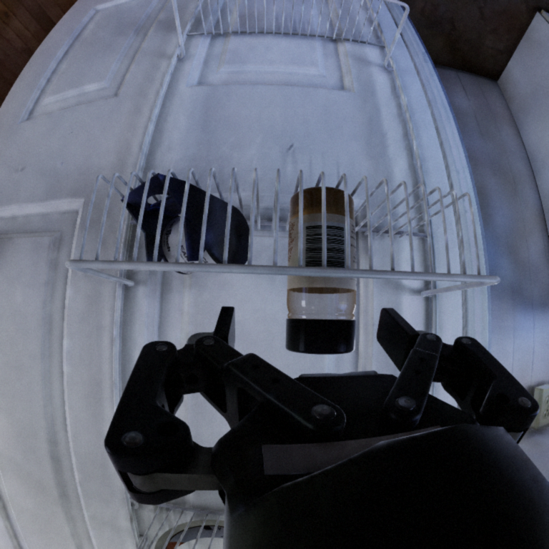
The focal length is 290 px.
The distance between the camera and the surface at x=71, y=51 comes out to 33.7 cm.
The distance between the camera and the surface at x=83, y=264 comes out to 14.0 cm.
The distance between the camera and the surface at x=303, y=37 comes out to 33.1 cm.
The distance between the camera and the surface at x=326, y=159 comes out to 28.9 cm.
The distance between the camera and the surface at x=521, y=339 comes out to 54.2 cm.
